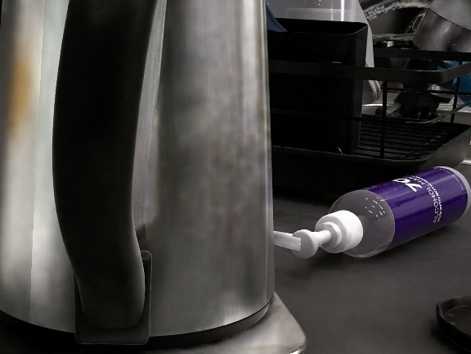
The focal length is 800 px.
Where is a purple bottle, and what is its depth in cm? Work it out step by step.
Position in the image: (438, 190)
Edge pixels: (392, 180), (412, 240)
Apparent span = √((412 - 392)² + (240 - 180)²) = 63 px
Physical span ≈ 4.6 cm
Depth = focal length · physical span / apparent span = 800 · 4.6 / 63 = 58.4 cm
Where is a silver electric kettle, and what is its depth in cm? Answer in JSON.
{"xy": [123, 248], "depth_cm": 30.8}
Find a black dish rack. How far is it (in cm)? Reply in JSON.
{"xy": [374, 71], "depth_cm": 65.1}
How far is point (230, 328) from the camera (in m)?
0.383
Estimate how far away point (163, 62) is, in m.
0.349
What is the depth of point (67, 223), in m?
0.300
